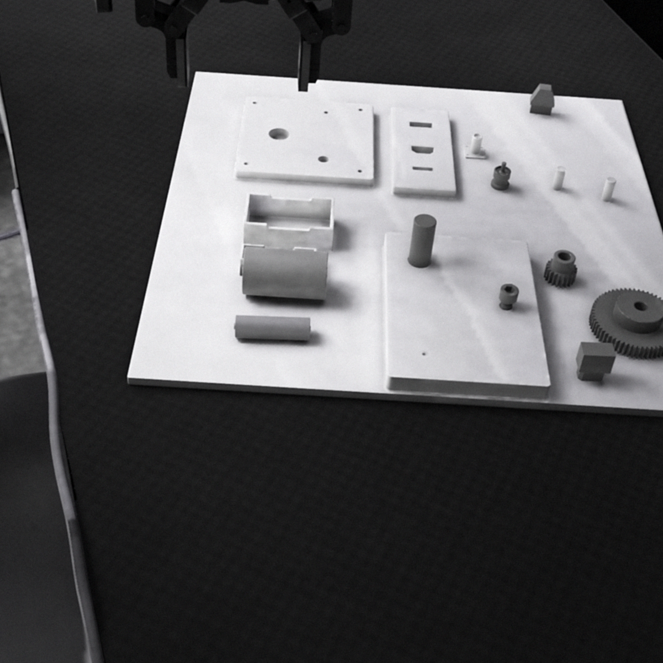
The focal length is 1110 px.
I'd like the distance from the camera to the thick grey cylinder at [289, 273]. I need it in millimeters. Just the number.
757
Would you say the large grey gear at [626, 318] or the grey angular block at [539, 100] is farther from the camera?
grey angular block
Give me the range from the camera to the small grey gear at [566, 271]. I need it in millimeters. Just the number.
799
